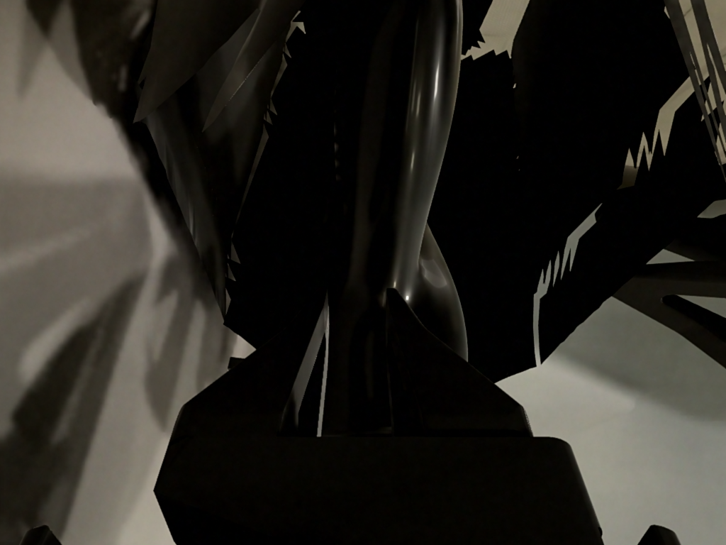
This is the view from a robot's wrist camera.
**Question:** How far is the point at (x=721, y=64) from where the picture was taken, in meters?
**Answer:** 0.067 meters

**Question:** How far is the black bag seen at (x=501, y=233) from where the picture was taken, in meters?
**Answer:** 0.267 meters

**Question:** How far is the point at (x=383, y=509) from where the picture was taken, in meters?
**Answer:** 0.081 meters

**Question:** How far is the point at (x=639, y=236) from where the picture was taken, in meters?
**Answer:** 0.155 meters

**Question:** How far is the point at (x=602, y=114) from where the picture was taken, in meters?
**Answer:** 0.184 meters

